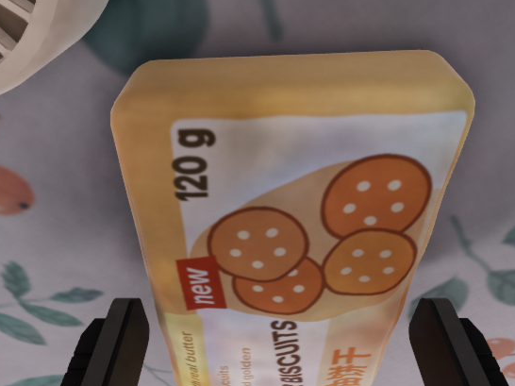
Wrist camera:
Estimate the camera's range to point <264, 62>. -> 81mm from the camera.
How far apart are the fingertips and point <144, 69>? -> approx 81mm
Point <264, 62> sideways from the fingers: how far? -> My estimate is 5mm to the left.
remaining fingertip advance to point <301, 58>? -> Roughly 9mm ahead of the tips.
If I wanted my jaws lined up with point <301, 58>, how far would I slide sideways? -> Maybe 3mm to the right.
